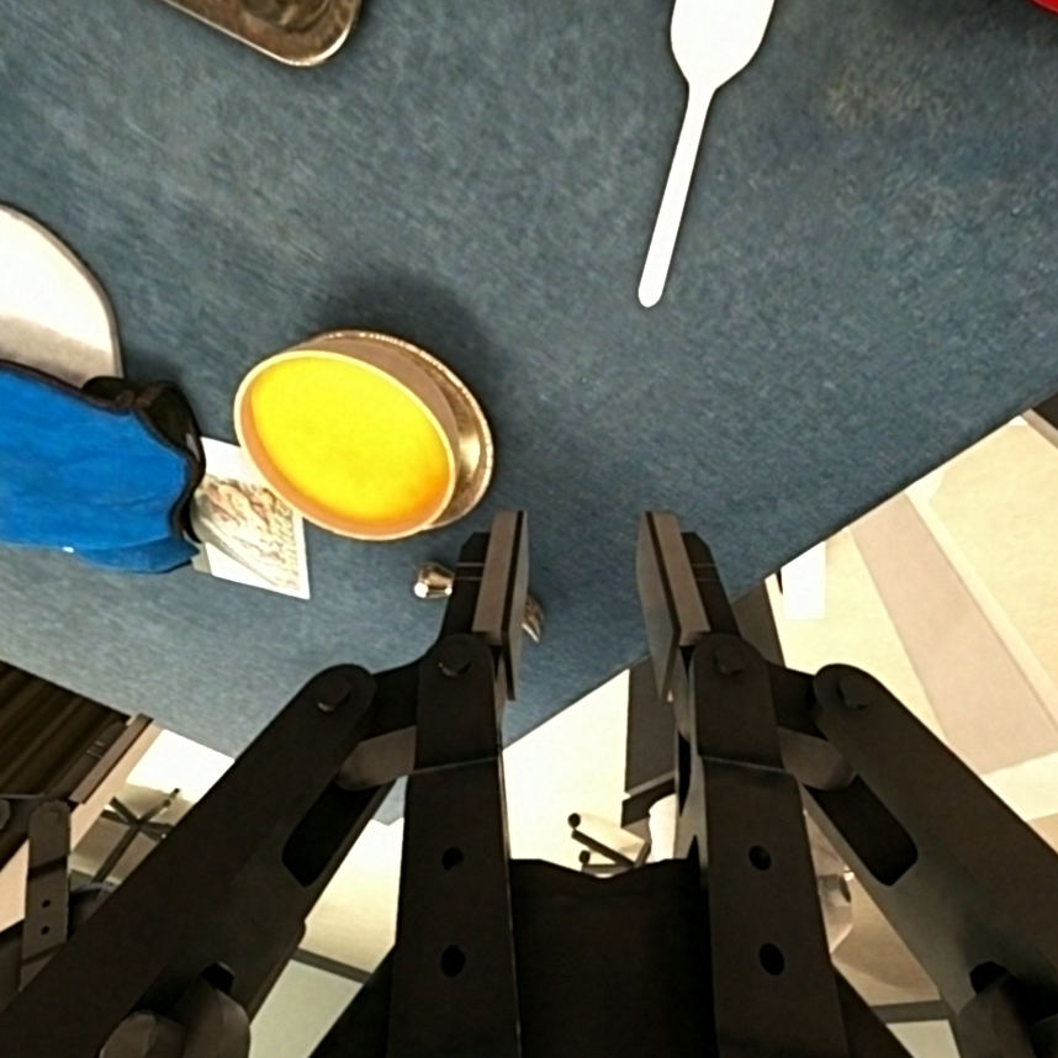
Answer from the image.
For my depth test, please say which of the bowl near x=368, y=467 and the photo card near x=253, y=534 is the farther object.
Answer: The photo card
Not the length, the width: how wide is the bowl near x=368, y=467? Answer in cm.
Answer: 11.6 centimeters
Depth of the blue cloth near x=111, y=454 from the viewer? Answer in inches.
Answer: 13.2 inches
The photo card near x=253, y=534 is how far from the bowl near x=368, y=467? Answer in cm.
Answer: 17.3 centimeters
